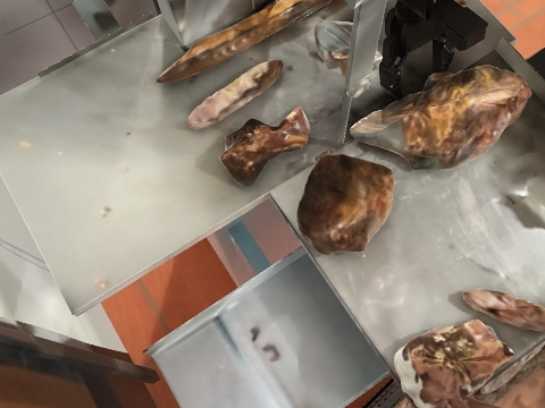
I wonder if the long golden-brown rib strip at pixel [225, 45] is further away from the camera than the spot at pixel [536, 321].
Yes
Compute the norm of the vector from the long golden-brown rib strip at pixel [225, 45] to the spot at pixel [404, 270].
About 475 mm
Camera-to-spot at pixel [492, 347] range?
About 872 mm
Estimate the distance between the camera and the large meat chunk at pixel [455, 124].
About 926 mm
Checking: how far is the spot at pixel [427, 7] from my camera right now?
About 835 mm
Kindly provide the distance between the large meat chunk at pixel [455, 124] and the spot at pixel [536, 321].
About 305 mm
